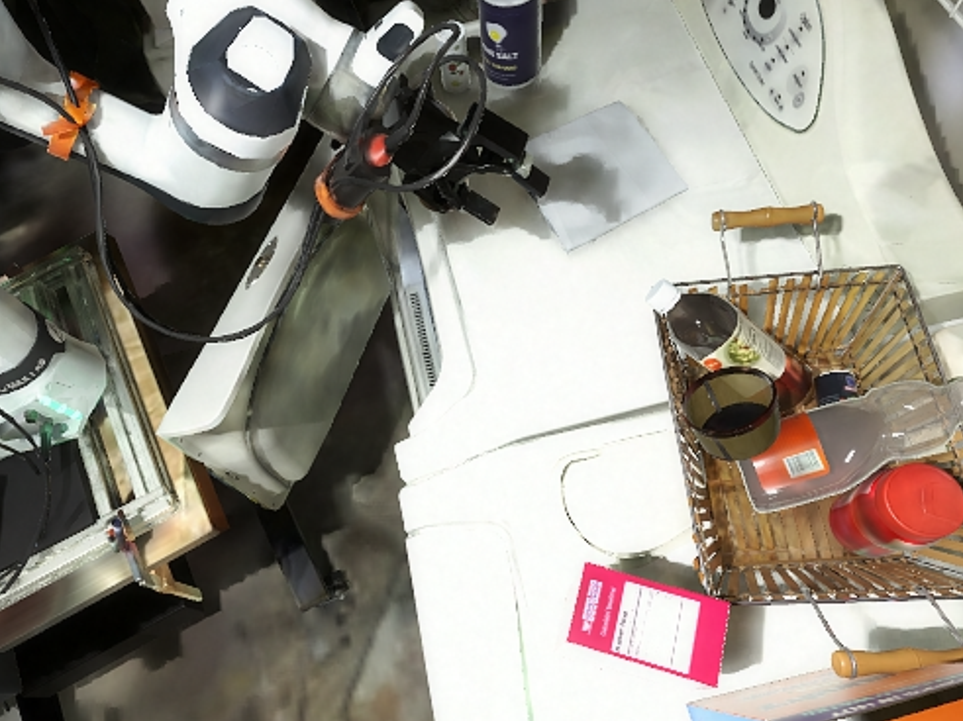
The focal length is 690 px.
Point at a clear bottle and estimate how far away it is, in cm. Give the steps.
Location: (842, 457)
Opposite edges: (873, 388), (898, 462)
Size in the image = √((898 − 873)² + (462 − 388)²) = 78 px
True size ≈ 7.1 cm
Depth = focal length × true size ÷ size in the image = 690 × 7.1 ÷ 78 = 62.8 cm
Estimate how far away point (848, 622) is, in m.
0.666
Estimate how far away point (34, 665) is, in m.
1.429
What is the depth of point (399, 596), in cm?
162.4
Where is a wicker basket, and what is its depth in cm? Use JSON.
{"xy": [742, 549], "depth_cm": 68.8}
